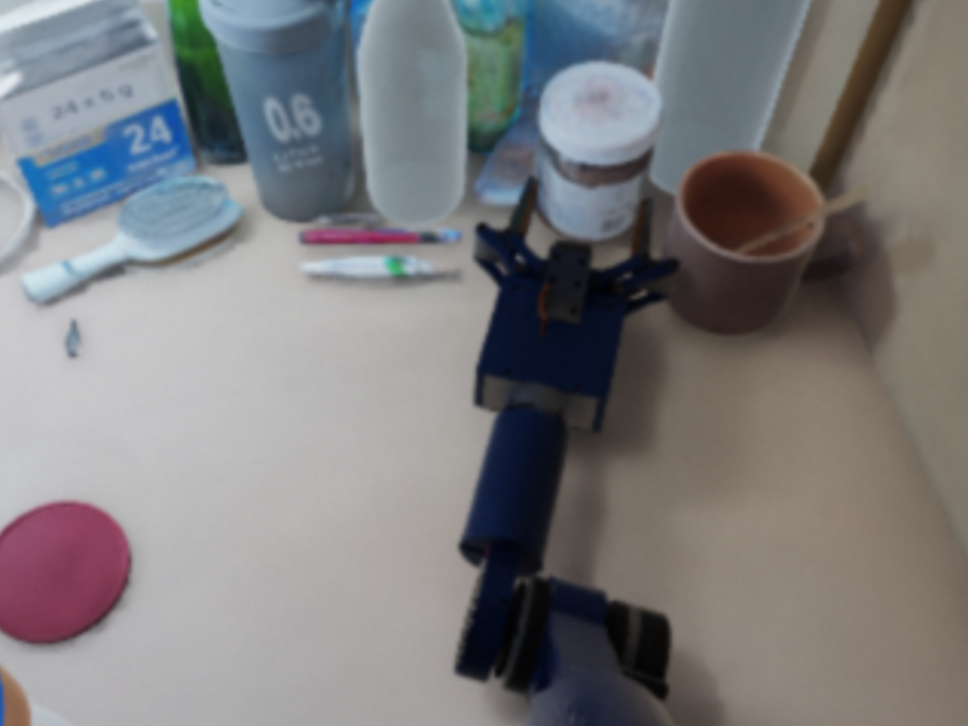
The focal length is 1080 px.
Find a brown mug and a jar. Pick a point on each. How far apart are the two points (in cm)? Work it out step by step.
Brown mug: pixel (719, 306), depth ≈ 72.0 cm
Jar: pixel (566, 196), depth ≈ 75.8 cm
Difference across the image ≈ 12.5 cm
Depth difference = 75.8 - 72.0 = 3.8 cm
Straight-line distance = sqrt(difference across the image^2 + depth difference^2) = sqrt(12.5^2 + 3.8^2) = 13.1 cm
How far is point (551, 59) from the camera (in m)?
0.832
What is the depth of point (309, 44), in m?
0.669
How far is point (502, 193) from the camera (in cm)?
81.1
